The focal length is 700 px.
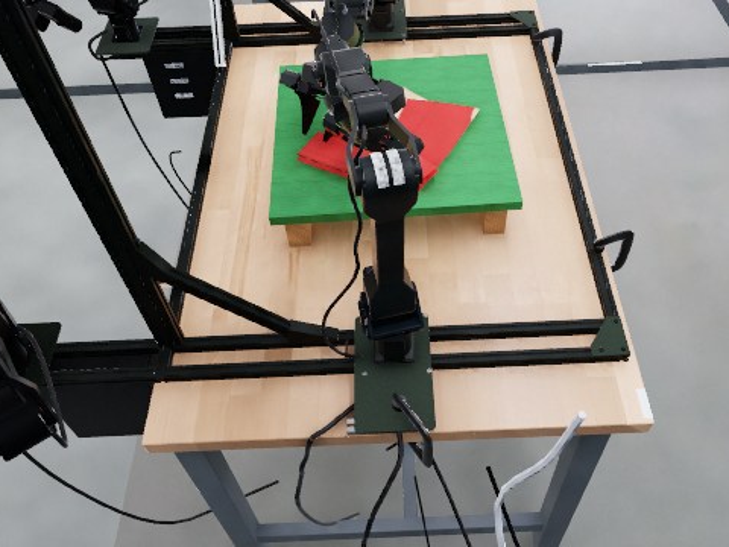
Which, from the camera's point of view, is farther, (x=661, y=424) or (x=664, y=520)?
(x=661, y=424)

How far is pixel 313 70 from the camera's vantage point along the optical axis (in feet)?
3.333

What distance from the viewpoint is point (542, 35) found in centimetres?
161.7

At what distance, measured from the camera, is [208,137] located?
4.916 feet

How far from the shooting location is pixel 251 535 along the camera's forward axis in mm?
1516

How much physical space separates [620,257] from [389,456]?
859 millimetres

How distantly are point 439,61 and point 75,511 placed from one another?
1406mm

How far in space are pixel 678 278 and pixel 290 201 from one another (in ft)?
4.654

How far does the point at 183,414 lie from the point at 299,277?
1.019 ft

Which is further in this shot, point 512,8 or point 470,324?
point 512,8

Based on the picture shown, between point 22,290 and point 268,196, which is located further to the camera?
point 22,290

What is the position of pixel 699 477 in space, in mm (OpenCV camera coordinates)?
(847, 517, 1740)

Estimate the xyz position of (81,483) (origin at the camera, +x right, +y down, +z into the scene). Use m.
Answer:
(-0.727, 0.541, 1.854)

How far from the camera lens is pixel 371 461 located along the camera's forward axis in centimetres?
183.4

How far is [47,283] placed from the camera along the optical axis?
228.5 centimetres

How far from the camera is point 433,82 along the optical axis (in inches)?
56.21

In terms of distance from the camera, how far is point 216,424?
1096mm
